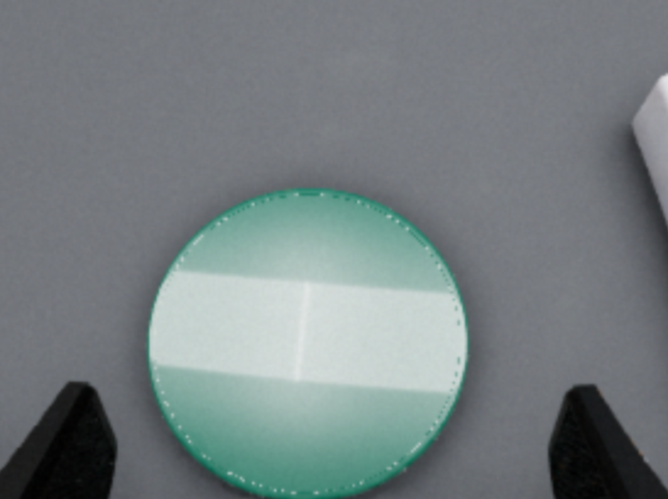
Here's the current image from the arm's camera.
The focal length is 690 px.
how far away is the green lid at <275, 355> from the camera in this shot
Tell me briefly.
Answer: Roughly 17.7 centimetres from the viewpoint.
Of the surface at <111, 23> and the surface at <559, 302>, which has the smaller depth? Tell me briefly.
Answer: Pretty sure it's the surface at <559, 302>.
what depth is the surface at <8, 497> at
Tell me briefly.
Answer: Roughly 10.0 centimetres from the viewpoint.
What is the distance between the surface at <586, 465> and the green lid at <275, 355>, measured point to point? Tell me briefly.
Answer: About 8.9 centimetres.
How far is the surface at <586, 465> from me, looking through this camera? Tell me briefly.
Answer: Close to 11.2 centimetres.
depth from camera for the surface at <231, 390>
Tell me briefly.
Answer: 17.4 centimetres, roughly.
